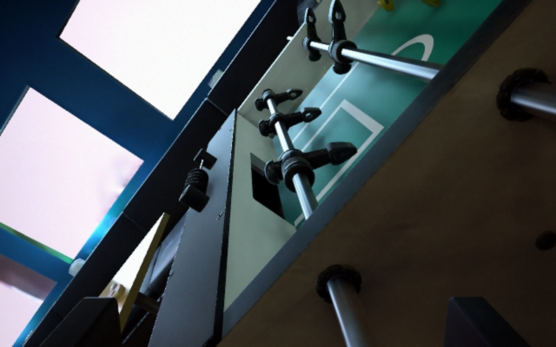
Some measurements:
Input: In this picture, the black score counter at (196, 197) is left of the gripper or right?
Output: left
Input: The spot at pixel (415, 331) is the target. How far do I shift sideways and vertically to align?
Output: 0.093 m right, 0.105 m down
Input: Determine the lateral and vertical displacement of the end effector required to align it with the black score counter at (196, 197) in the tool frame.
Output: 0.110 m left, 0.085 m down
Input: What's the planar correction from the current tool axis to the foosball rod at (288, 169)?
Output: 0.010 m right, 0.025 m down
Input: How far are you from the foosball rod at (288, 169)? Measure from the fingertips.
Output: 0.300 m
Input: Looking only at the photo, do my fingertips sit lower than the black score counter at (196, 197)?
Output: yes
